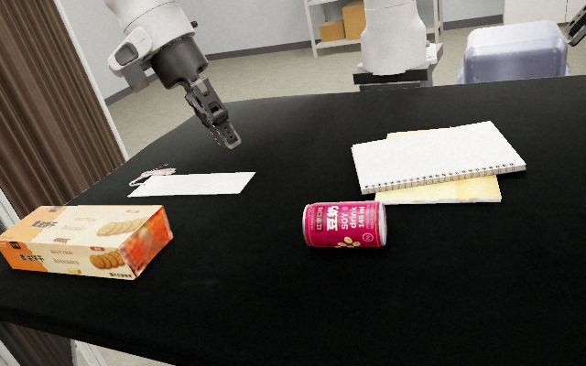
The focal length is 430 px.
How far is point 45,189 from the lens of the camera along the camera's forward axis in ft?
3.850

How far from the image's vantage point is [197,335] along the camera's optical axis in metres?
0.424

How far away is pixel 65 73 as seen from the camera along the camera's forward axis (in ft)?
4.180

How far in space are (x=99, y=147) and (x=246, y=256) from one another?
1.062 metres

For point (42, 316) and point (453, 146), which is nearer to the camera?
point (42, 316)

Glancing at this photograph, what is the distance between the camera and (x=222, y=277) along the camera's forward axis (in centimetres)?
49.3

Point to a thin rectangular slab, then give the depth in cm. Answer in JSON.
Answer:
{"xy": [480, 192], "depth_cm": 52.0}

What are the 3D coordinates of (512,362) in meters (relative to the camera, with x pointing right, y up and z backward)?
(0.170, -0.140, -0.331)

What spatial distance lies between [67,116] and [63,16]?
30.0cm

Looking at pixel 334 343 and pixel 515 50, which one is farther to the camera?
pixel 515 50

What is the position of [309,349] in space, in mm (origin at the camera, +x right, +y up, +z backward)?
(15, -149, -382)

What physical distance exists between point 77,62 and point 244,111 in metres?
0.669

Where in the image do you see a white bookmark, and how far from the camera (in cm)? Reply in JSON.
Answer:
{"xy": [161, 187], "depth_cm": 73.7}

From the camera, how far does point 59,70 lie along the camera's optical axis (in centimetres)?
125.7

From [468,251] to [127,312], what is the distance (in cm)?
37.7

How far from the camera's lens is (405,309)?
39.8 centimetres

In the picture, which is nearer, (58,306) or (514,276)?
(514,276)

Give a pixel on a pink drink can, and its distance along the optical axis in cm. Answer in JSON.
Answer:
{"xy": [361, 222], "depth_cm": 45.7}

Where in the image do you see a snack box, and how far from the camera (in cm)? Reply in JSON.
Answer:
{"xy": [106, 244], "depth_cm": 50.9}

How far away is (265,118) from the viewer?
93.5cm

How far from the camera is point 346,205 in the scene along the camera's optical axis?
0.475 meters

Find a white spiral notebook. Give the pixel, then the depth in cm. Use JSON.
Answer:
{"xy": [419, 160], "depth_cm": 60.0}
